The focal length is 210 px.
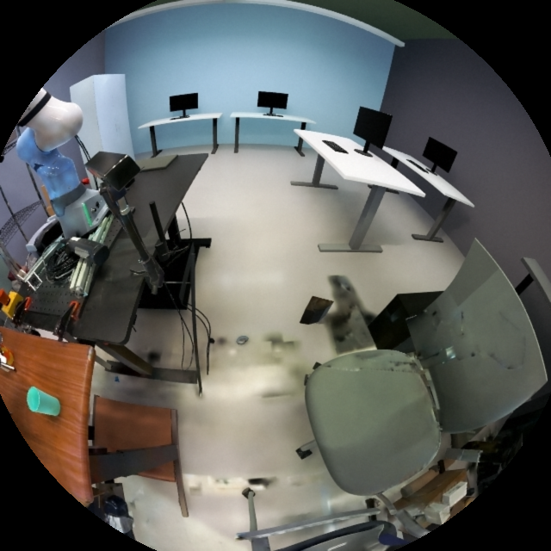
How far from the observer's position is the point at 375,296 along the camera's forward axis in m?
1.444

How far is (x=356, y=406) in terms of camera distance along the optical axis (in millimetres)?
494

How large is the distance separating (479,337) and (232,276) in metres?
1.388

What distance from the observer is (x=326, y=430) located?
0.453 metres

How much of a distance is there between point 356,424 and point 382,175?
4.950ft

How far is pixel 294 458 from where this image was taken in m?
0.728

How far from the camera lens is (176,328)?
3.672ft

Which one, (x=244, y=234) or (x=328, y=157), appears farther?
(x=244, y=234)

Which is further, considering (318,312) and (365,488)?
(318,312)

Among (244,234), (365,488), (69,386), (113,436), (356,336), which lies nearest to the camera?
(69,386)

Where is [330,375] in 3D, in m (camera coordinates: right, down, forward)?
(0.166, 0.305, 0.563)

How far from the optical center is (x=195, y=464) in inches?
25.44

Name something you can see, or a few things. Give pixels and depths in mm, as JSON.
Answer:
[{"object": "flat gray-green slab", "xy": [163, 163], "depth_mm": 911}]

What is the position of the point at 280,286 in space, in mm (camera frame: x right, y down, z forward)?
(32, 74, 1415)

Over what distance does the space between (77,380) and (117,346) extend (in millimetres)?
432

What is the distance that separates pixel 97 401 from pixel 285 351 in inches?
44.76

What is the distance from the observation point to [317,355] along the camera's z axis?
3.653 ft

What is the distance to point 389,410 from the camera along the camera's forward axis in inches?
19.01
